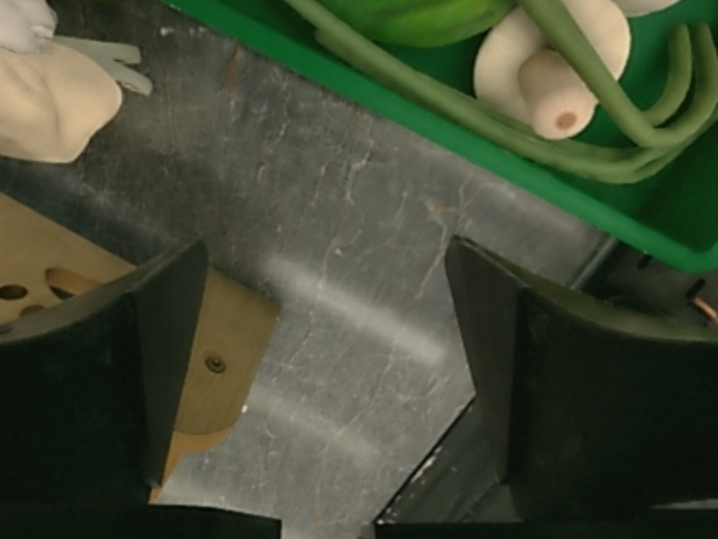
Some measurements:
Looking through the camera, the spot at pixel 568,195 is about 23.4 centimetres away.
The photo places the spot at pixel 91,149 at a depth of 28.3 centimetres.
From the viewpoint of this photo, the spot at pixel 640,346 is 6.6 centimetres away.
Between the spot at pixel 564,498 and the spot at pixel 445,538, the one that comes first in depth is the spot at pixel 445,538.
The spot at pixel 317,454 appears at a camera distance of 37.4 centimetres.
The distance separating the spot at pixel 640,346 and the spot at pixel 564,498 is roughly 4.3 centimetres.
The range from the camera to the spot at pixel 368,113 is 27.8 centimetres.
